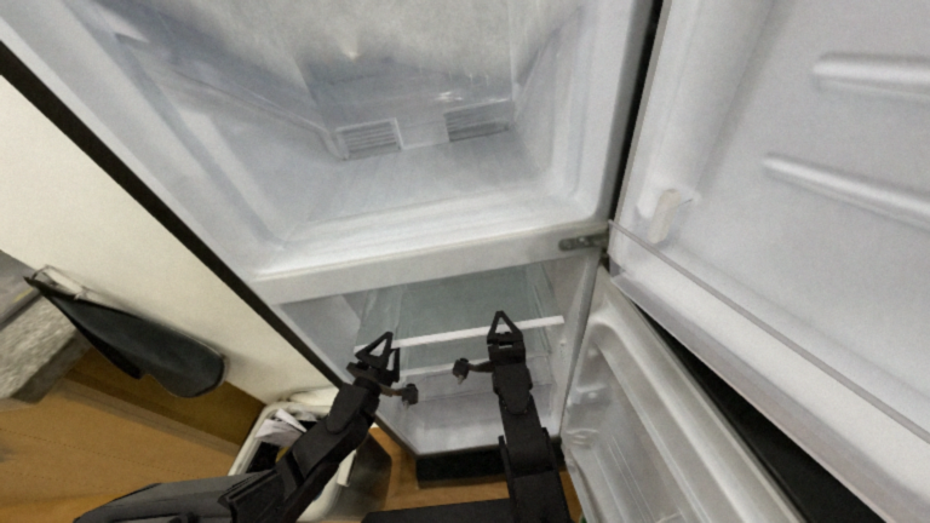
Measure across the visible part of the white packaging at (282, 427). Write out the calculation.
Physical span ≈ 9.2 cm
Endpoints: (267, 443), (292, 417)
Span in pixels = √((292 - 267)² + (443 - 417)²) = 36 px
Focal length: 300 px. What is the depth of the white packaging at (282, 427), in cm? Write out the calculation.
Depth = focal length × physical span / span in pixels = 300 × 9.2 / 36 = 76.7 cm
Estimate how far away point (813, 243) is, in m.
0.18
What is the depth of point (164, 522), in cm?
14.2
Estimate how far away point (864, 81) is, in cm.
13.8
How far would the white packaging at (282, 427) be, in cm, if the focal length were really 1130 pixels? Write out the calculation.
Depth = focal length × physical span / span in pixels = 1130 × 9.2 / 36 = 288.8 cm
